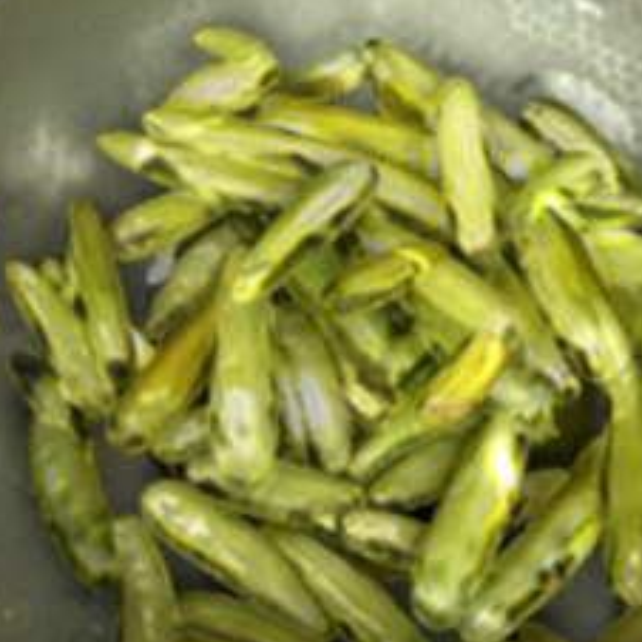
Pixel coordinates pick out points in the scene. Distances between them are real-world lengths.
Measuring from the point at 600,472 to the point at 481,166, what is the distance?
0.072 meters

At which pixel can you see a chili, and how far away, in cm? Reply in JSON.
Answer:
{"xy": [464, 512], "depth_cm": 38.1}

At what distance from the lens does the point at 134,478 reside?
0.407 m

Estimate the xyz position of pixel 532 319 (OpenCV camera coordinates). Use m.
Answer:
(0.047, -0.001, 0.405)

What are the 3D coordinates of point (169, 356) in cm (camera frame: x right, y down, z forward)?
(-3.4, 0.8, 40.3)

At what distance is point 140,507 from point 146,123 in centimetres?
8.9

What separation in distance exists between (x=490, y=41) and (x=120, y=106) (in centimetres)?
8.9

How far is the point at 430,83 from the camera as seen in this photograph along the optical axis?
0.425 meters

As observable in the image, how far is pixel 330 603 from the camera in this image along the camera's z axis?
1.275 feet

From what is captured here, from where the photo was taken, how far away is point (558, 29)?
428 millimetres

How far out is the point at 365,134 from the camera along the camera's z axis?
1.383 ft

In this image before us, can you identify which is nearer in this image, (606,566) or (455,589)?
(455,589)

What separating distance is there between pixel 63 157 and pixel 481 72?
0.334 ft

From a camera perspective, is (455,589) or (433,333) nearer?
(455,589)

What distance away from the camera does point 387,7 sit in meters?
0.429

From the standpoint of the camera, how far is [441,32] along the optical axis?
431 mm

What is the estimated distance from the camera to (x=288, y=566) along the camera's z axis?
38.9 centimetres
